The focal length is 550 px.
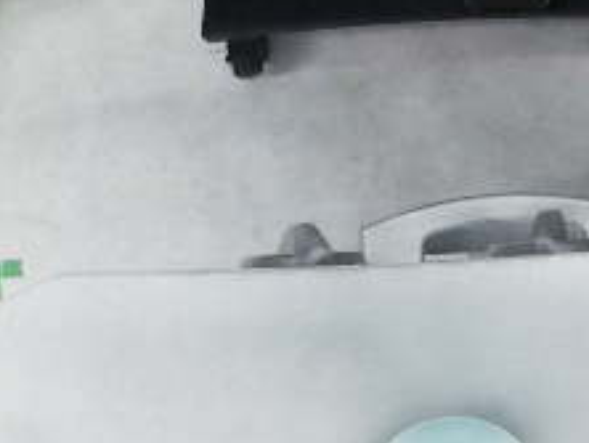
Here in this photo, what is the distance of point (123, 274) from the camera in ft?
0.438

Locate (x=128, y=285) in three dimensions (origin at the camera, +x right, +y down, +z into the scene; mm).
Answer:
(-42, 16, 133)

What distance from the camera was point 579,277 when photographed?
10.4cm

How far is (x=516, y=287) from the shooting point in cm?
10.8

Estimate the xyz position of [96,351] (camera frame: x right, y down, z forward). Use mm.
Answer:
(-53, 33, 135)

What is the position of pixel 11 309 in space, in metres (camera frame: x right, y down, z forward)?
(-0.083, 0.025, 0.144)

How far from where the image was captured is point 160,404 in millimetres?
129

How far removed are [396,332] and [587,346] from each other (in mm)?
42

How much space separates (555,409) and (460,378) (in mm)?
23

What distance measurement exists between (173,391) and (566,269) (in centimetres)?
9.6

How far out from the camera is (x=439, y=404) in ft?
0.365

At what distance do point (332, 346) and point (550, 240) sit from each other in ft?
0.222

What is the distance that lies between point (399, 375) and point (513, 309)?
0.029m

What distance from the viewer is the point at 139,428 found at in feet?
0.430

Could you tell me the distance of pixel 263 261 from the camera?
157 millimetres

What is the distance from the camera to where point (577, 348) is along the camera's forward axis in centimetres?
10.4

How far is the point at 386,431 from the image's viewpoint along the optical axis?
0.375 feet

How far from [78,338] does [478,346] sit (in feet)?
0.331
